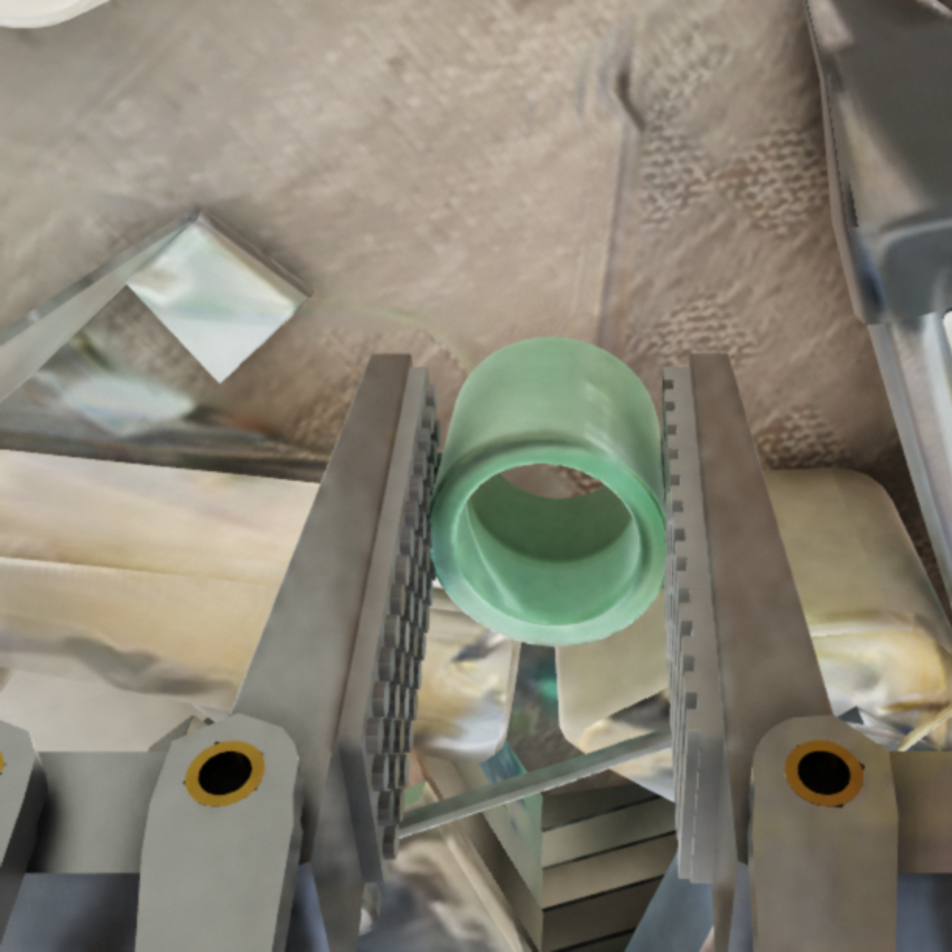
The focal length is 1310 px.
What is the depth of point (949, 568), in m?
0.194
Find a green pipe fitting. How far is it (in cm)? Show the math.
Position in the image: (590, 397)
Opposite edges: (534, 337), (554, 646)
Span in pixels = sqrt((554 - 534)^2 + (646 - 337)^2) = 310 px
True span: about 4.0 cm
Depth = focal length * true span / span in pixels = 1310 * 4.0 / 310 = 16.9 cm
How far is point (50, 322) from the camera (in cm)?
17.6
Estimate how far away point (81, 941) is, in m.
0.104
